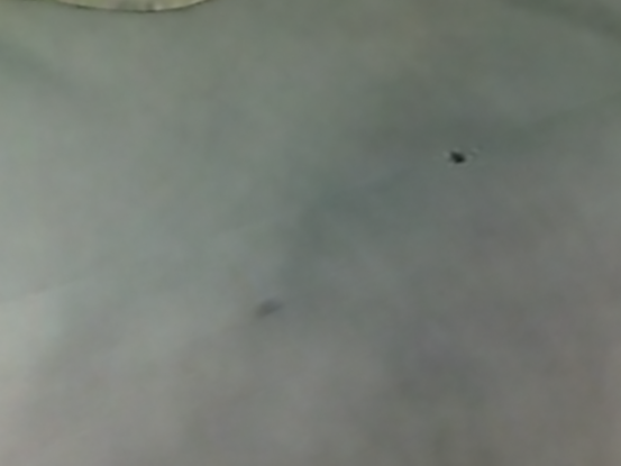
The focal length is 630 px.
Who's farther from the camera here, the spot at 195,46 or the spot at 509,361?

The spot at 195,46

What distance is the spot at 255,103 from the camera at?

18.9 centimetres

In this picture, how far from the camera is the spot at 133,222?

17.1 centimetres

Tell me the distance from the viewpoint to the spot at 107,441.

15.5 centimetres

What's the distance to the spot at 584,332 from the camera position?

16.2 centimetres

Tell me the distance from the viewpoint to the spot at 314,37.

20.0 centimetres

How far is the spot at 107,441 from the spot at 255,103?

10.7 centimetres

